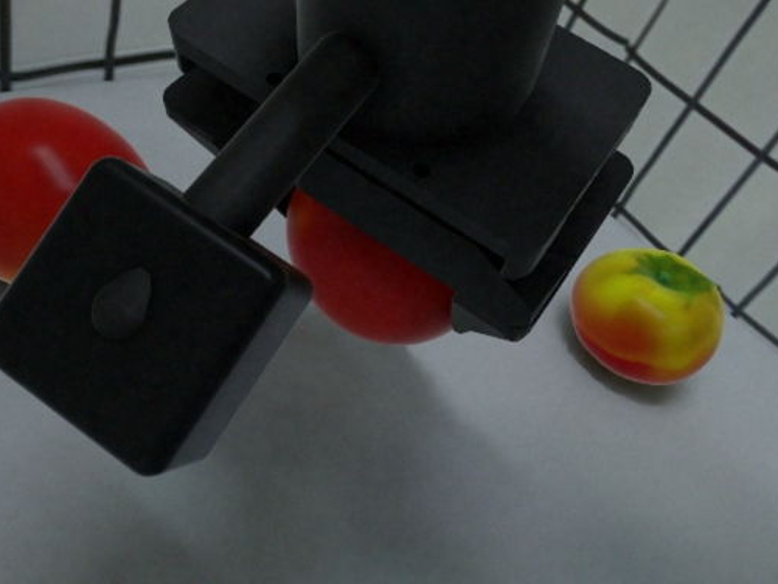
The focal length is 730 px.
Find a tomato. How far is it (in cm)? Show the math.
Location: (629, 289)
Edge pixels: (571, 316), (723, 316)
Apparent size = 723 − 571 = 152 px
True size ≈ 7.3 cm
Depth = focal length × true size ÷ apparent size = 730 × 7.3 ÷ 152 = 35.1 cm
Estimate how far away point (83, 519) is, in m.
0.211
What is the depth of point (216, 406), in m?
0.125
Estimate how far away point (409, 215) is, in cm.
16.9
